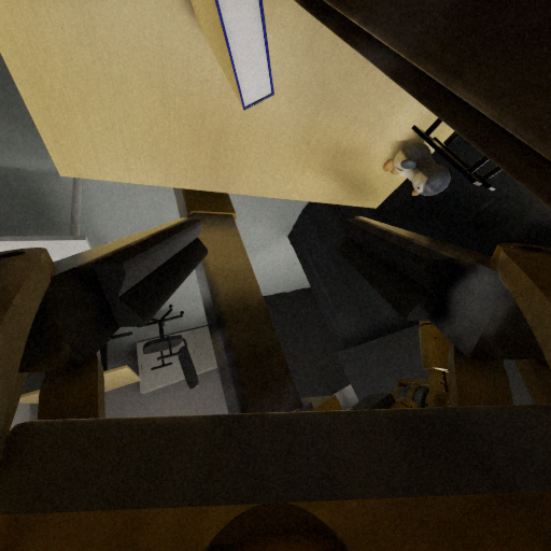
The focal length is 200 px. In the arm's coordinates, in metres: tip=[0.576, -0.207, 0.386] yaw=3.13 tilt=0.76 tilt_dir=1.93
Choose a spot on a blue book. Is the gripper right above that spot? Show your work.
Blue book: pixel (229, 43)
Spot straight below the gripper: (172, 8)
Error right in the picture: about 0.027 m
Error up in the picture: about 0.030 m (measured in the arm's xy plane; from this camera angle, the point appears below the landing spot)
Picture right, in the arm's axes = (cos(yaw), sin(yaw)) = (cos(3.13), sin(3.13)) = (-1.000, 0.012)
Picture up, in the arm's axes = (-sin(yaw), cos(yaw)) = (-0.012, -1.000)
Move = error right * picture right + error up * picture up = 0.027 * (-1.000, 0.012) + 0.030 * (-0.012, -1.000) = (-0.027, -0.030) m
Target = tip + move = (0.576, -0.207) + (-0.027, -0.030) = (0.549, -0.237) m
Distance to move = sqrt((-0.027)^2 + (-0.030)^2) = 0.040 m
Lined up (within 0.02 m)? 0.040 >= 0.02, so no
